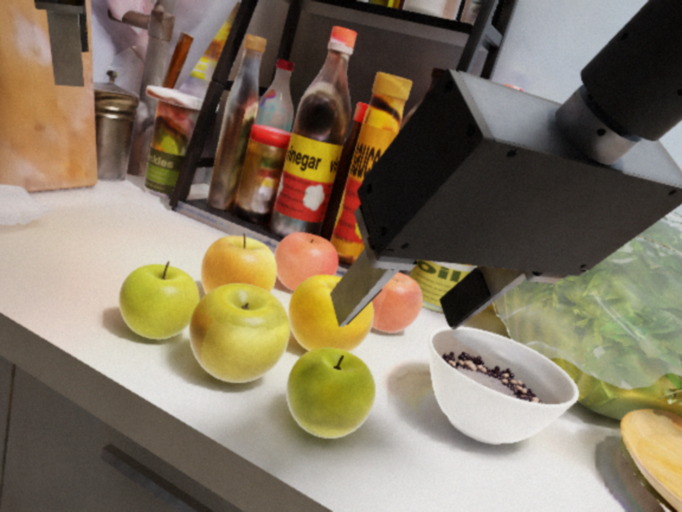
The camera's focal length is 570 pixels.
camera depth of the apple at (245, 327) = 41.3 cm
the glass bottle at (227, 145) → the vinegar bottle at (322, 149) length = 15.6 cm
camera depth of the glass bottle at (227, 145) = 83.1 cm
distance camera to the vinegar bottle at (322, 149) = 76.8 cm
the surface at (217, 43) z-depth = 86.1 cm
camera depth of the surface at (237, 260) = 53.7 cm
